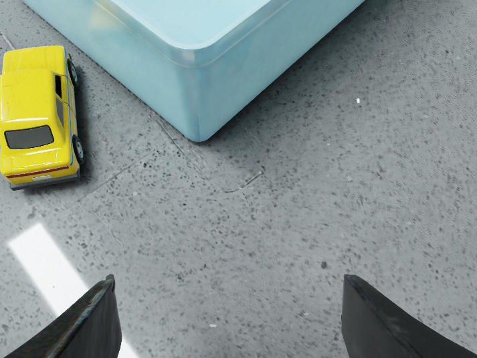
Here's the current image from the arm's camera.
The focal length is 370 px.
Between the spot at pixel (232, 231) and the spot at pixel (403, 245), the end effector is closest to the spot at pixel (232, 231).
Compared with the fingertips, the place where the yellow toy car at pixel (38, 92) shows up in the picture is higher.
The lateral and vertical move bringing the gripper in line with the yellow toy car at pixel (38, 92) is 11.4 cm to the left and 5.2 cm up.
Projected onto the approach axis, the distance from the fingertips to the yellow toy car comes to 14.0 cm.
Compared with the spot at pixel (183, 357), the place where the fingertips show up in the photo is higher.
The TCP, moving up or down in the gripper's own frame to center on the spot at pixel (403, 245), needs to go 4.4 cm down.
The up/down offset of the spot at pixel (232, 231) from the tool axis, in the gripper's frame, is 3.3 cm down.
